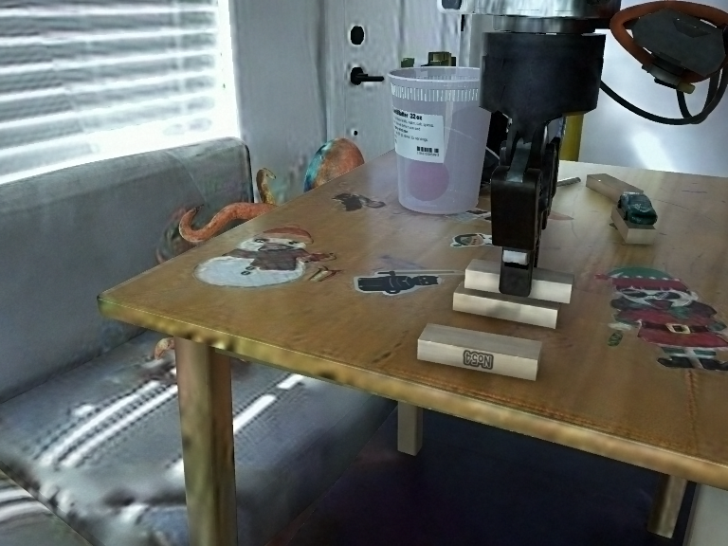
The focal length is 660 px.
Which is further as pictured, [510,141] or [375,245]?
[375,245]

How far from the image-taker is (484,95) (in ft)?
1.375

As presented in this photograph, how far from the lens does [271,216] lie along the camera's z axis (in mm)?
695

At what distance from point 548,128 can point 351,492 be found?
81.5 cm

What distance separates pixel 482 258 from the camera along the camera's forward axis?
58.7 cm

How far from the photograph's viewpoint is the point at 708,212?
70.2cm

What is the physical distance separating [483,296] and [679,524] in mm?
757

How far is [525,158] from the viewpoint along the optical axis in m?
0.400

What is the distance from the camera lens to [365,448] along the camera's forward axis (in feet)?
3.864

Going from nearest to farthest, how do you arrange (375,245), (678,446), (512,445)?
(678,446)
(375,245)
(512,445)

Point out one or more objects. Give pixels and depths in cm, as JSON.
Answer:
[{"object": "translucent plastic tub", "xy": [427, 119], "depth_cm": 65.1}, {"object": "wooden block", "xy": [437, 345], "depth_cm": 41.8}, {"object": "green toy car", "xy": [644, 209], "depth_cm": 61.9}, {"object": "orange octopus", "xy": [239, 211], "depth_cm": 154.1}]

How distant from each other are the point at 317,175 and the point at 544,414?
123.7 centimetres

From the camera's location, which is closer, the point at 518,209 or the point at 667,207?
the point at 518,209

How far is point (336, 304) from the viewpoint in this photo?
502 millimetres

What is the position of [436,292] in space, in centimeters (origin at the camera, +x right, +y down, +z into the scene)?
(5.7, 1.5, 52.2)

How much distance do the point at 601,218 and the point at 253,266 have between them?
365 mm

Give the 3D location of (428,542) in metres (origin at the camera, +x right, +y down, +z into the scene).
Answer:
(0.096, 0.400, 0.979)

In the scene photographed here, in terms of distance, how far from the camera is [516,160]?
1.315 feet
